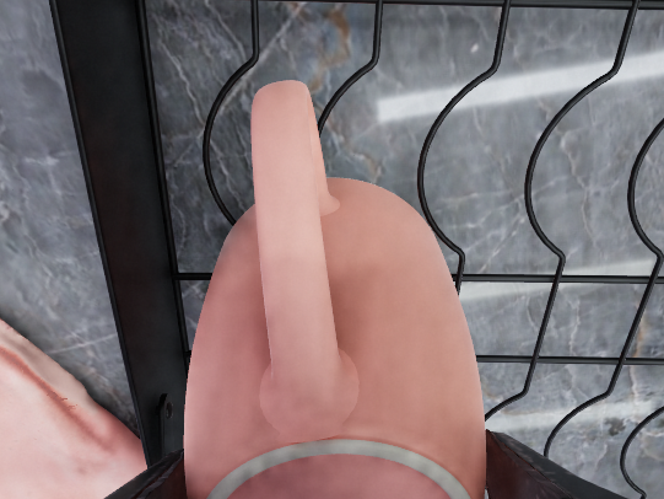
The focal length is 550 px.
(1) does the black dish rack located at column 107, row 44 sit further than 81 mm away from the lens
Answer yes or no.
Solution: yes
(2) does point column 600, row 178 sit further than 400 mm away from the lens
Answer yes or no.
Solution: no
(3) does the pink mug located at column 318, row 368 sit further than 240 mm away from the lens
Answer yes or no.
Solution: no
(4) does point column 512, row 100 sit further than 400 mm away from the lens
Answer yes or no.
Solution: no
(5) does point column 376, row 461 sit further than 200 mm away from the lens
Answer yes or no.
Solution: no
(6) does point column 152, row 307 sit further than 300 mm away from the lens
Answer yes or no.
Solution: no
